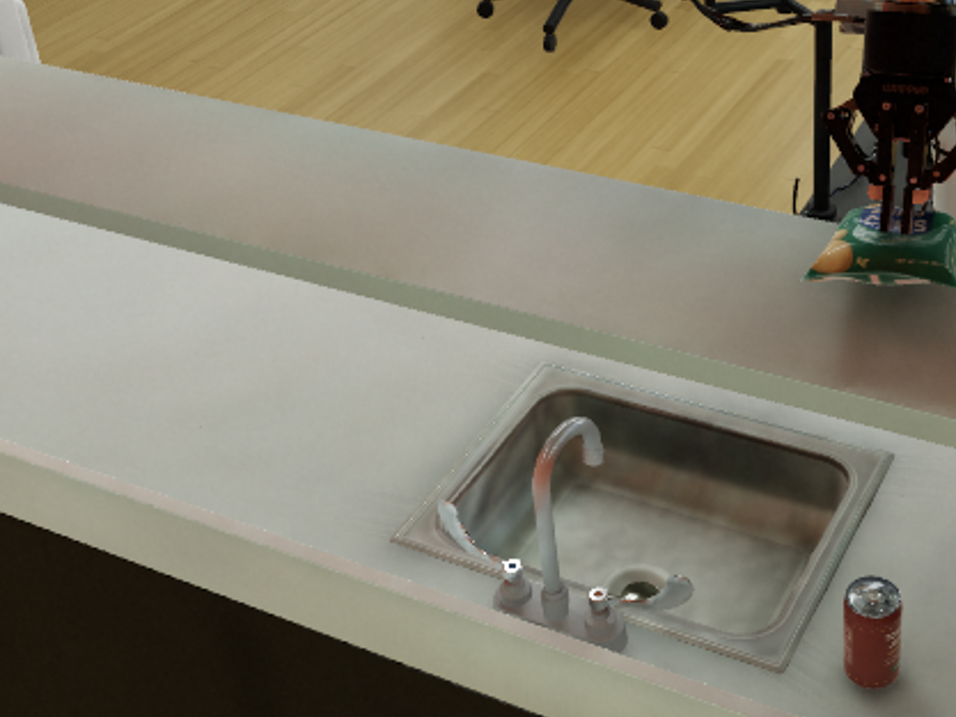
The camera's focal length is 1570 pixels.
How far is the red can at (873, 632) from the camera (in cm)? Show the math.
Actual size ≈ 11.1 cm
Edges: (873, 577), (873, 689)
Apparent size = 689 - 577 = 112 px
Depth = focal length * actual size / apparent size = 1570 * 11.1 / 112 = 155.6 cm
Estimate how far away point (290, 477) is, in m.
1.905
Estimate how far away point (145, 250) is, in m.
2.384
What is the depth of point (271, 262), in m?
1.431
